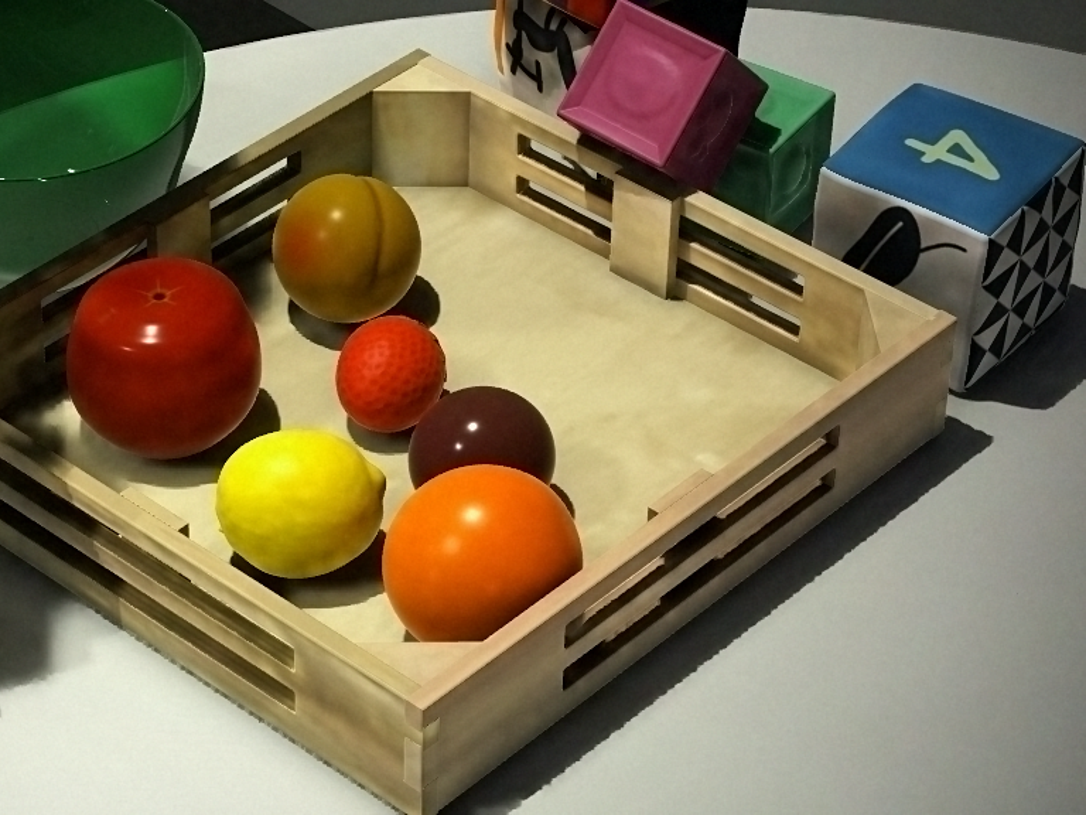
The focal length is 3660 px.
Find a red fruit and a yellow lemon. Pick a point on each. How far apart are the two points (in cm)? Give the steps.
Red fruit: at (129, 331), depth ≈ 136.9 cm
Yellow lemon: at (330, 504), depth ≈ 131.8 cm
Difference across the image ≈ 9.9 cm
Depth difference = 136.9 − 131.8 = 5.1 cm
Distance = √(difference across the image² + depth difference²) = √(9.9² + 5.1²) = 11.1 cm
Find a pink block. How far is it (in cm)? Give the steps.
Pixel: (679, 108)
Edges: (587, 56), (742, 136)
Span in pixels = √((742 − 587)² + (136 − 56)²) = 174 px
Actual span ≈ 7.4 cm
Depth = focal length × actual span / span in pixels = 3660 × 7.4 / 174 = 155.7 cm
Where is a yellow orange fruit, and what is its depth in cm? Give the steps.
Pixel: (348, 255)
Edges: (273, 248), (421, 248)
Span in pixels = 421 − 273 = 148 px
Actual span ≈ 5.9 cm
Depth = focal length × actual span / span in pixels = 3660 × 5.9 / 148 = 145.9 cm
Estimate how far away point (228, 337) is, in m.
1.376
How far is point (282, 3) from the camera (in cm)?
300.2
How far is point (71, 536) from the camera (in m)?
1.331
